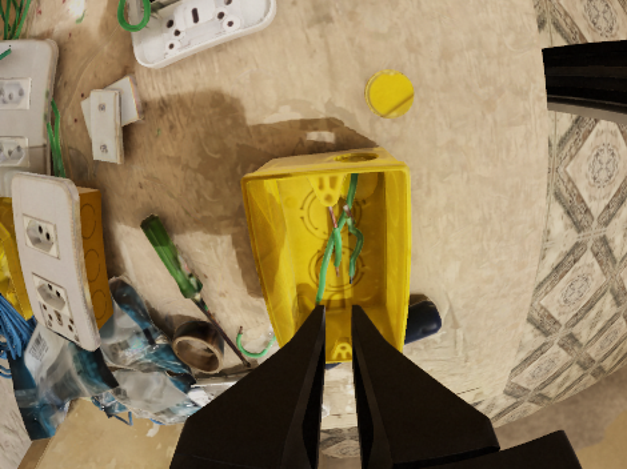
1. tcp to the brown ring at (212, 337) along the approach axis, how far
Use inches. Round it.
2 inches forward.
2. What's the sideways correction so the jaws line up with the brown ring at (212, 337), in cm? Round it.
Something like 9 centimeters left.
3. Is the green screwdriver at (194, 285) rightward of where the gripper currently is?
Nope
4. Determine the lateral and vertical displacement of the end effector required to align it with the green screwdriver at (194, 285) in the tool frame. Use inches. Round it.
Go 4 inches left and 1 inch down.
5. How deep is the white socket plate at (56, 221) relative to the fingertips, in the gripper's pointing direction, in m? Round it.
0.02 meters ahead.
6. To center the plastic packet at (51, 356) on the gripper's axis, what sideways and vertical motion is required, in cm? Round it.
It's 28 centimeters left and 11 centimeters down.
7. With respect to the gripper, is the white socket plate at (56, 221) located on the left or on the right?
The answer is left.
